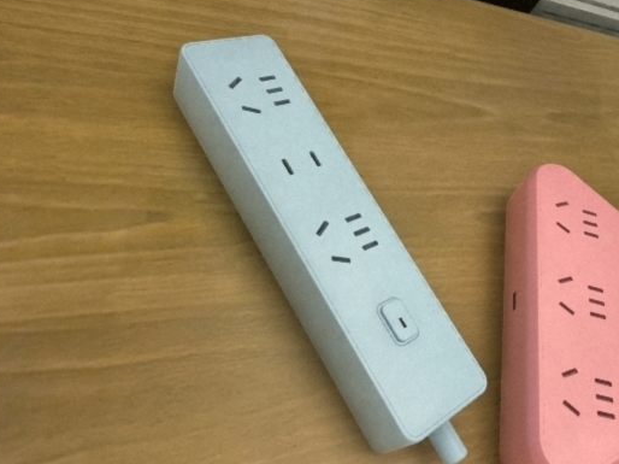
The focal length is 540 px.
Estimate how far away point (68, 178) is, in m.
0.20
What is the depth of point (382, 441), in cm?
18.6
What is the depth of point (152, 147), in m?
0.22
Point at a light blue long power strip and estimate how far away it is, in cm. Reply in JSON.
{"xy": [276, 134], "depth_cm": 20.9}
